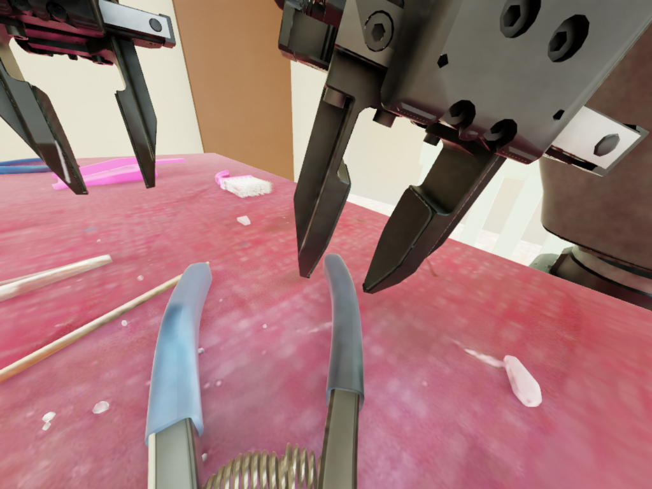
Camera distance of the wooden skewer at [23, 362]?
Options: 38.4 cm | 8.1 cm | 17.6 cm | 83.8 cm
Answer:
8.1 cm
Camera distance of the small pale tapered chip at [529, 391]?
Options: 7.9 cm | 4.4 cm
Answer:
7.9 cm
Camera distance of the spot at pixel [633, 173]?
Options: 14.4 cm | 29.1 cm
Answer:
14.4 cm
